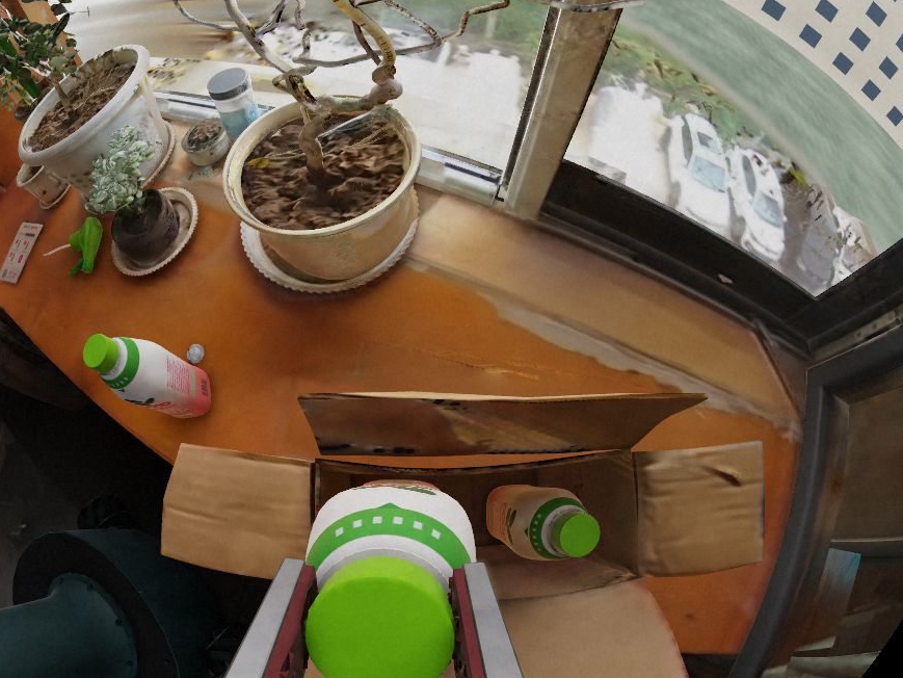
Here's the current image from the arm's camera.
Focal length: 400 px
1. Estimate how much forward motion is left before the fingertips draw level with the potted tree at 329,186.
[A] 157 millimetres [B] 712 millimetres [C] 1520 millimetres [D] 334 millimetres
[D] 334 millimetres
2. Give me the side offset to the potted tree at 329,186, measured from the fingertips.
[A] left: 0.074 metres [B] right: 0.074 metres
[A] left: 0.074 metres
